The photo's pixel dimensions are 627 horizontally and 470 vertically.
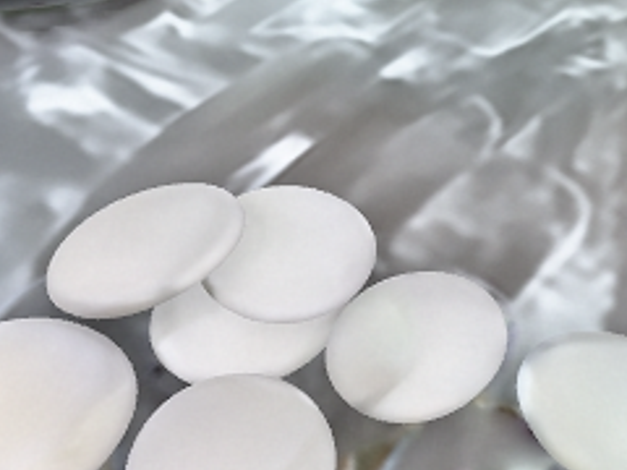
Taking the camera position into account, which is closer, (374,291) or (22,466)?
(22,466)

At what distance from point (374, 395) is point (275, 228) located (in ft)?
0.17

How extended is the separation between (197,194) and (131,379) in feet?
0.16

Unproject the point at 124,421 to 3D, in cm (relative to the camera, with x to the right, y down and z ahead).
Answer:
(-3.7, 3.7, 18.3)

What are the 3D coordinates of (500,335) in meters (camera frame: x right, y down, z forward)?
(0.042, 0.023, 0.192)

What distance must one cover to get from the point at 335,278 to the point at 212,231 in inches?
1.18

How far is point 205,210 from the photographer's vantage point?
0.692ft

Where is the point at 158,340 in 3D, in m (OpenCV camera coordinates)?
(-0.033, 0.022, 0.194)

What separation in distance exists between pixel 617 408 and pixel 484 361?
0.03m

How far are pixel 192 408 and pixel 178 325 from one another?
2.2cm

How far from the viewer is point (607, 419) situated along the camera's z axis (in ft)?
0.58

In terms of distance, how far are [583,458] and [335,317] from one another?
0.06 meters

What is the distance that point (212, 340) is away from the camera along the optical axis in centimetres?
19.3

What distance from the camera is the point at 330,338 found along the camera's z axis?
19.5 cm

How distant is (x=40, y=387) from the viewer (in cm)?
18.7

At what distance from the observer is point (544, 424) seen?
0.582ft

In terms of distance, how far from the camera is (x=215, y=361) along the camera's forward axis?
0.19m

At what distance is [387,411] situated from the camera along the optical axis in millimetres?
181

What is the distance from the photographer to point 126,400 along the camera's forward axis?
0.19 m
